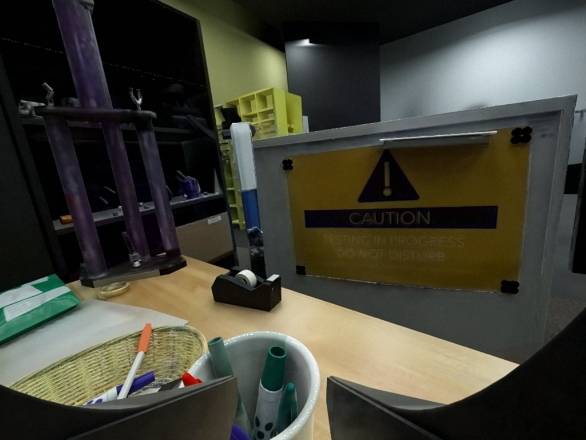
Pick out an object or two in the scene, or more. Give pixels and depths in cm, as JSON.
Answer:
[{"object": "black tape dispenser", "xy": [269, 294], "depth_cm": 45.4}, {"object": "green packet", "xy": [21, 310], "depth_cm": 46.9}]

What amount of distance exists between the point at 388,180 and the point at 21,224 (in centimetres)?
141.9

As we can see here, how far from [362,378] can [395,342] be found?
84 mm

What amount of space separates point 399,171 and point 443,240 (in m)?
0.33

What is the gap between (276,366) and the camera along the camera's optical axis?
180 mm

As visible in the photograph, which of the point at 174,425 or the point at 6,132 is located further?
the point at 6,132

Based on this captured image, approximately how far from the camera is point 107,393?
0.28 m

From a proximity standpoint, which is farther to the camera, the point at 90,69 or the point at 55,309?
the point at 90,69

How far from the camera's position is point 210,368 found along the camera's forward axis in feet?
0.60

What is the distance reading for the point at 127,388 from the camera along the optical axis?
0.896 ft

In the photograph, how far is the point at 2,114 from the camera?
868mm

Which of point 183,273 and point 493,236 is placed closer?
point 183,273

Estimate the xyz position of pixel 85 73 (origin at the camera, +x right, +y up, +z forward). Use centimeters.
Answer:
(-49.2, 34.8, 58.6)

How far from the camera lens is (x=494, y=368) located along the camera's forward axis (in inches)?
12.01

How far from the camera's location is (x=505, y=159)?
84.7 centimetres

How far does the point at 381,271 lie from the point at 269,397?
103.1cm

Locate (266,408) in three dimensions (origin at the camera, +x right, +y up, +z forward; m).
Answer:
(-0.020, -0.140, 0.183)

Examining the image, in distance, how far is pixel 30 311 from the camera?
0.47 metres
